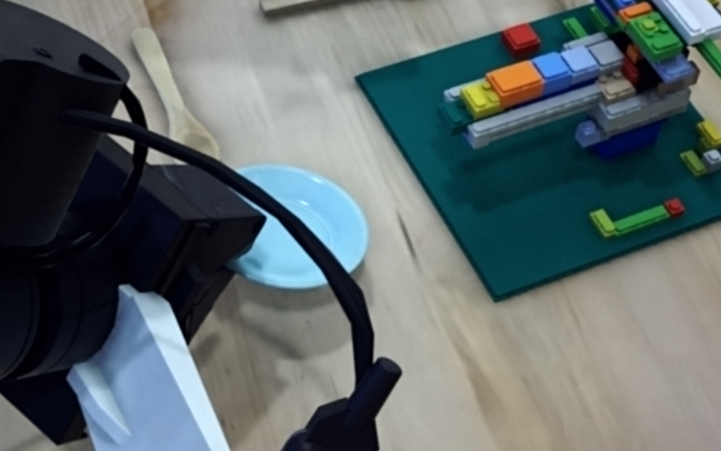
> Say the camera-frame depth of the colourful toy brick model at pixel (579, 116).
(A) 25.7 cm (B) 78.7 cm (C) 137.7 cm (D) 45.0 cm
B
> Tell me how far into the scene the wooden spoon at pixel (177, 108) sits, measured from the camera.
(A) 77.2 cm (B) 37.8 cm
A
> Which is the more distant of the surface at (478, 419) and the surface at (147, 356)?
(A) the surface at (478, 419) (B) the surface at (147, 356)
A
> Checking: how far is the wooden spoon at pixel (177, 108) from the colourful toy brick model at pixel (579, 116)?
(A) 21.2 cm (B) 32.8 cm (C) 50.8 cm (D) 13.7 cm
A
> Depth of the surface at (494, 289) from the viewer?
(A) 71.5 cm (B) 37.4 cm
A
